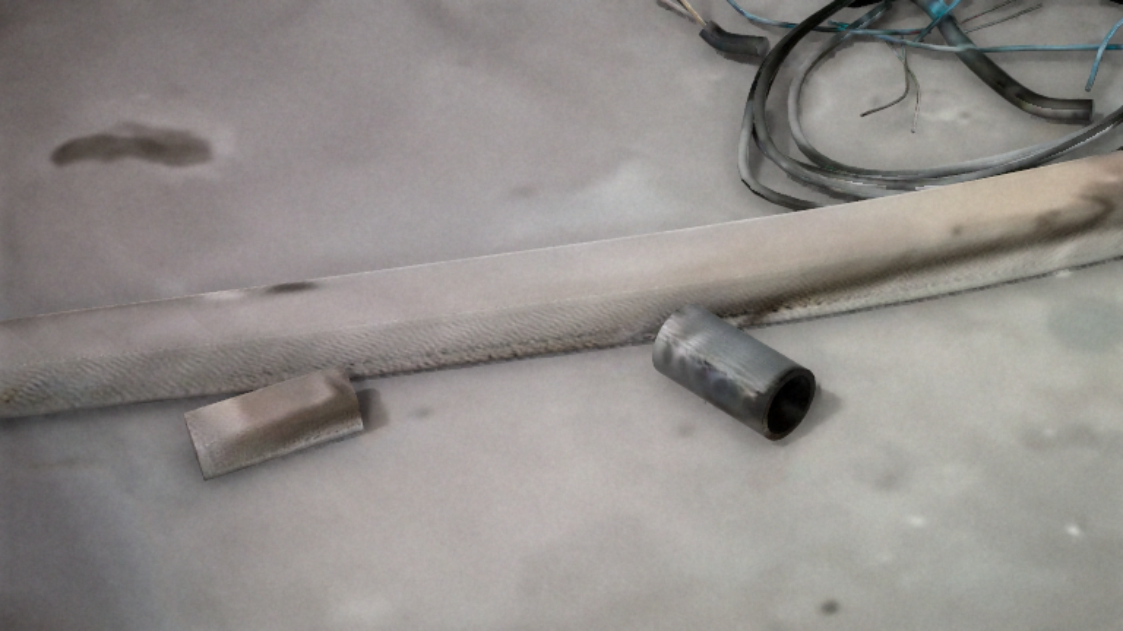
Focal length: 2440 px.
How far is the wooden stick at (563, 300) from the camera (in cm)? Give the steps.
True size ≈ 4.4 cm
Edge pixels: (555, 246), (571, 350)
Size in pixels = √((571 - 555)² + (350 - 246)²) = 105 px
Distance from the camera = focal length · true size / size in pixels = 2440 · 4.4 / 105 = 102.2 cm
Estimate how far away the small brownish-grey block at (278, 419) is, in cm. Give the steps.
True size ≈ 6.8 cm
Edge pixels: (193, 447), (356, 395)
Size in pixels = √((356 - 193)² + (447 - 395)²) = 171 px
Distance from the camera = focal length · true size / size in pixels = 2440 · 6.8 / 171 = 97.0 cm
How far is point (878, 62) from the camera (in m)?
1.15
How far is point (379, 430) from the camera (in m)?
1.00
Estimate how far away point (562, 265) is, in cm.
101.3
